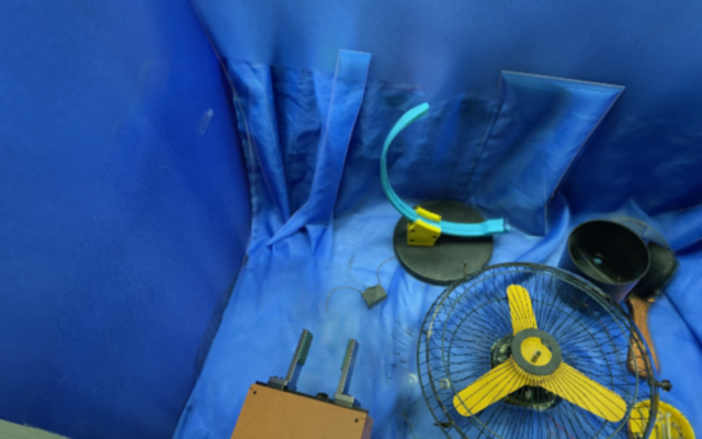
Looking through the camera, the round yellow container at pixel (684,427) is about 59 centimetres away.
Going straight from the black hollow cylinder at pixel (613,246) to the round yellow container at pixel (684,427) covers 26 centimetres.
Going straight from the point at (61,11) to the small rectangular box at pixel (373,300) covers 55 centimetres.
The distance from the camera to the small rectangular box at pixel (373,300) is 73 centimetres.
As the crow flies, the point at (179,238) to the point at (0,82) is 30 centimetres.
